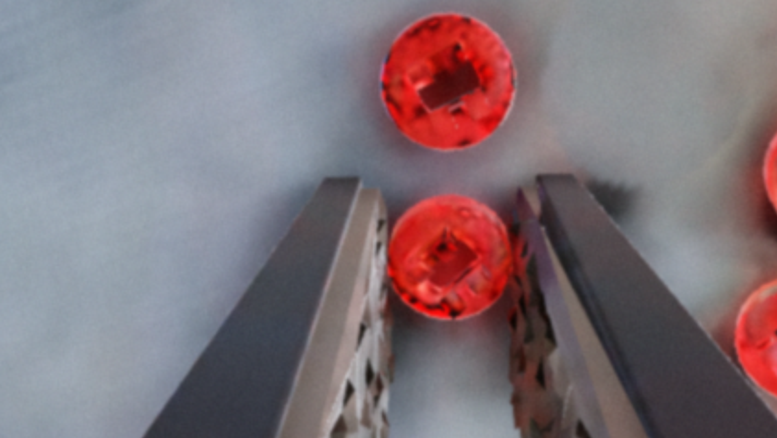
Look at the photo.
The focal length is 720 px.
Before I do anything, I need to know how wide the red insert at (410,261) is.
1.3 centimeters
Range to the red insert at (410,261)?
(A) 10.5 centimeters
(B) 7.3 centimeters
B
